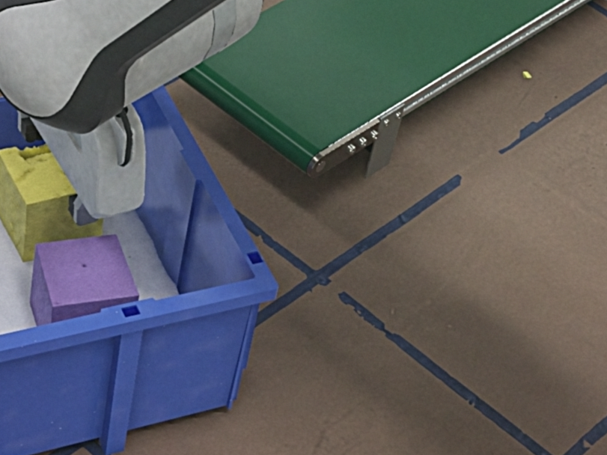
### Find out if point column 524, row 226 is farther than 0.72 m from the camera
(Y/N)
Y

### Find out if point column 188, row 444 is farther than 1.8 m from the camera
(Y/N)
N

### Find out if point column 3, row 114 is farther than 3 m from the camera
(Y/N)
N

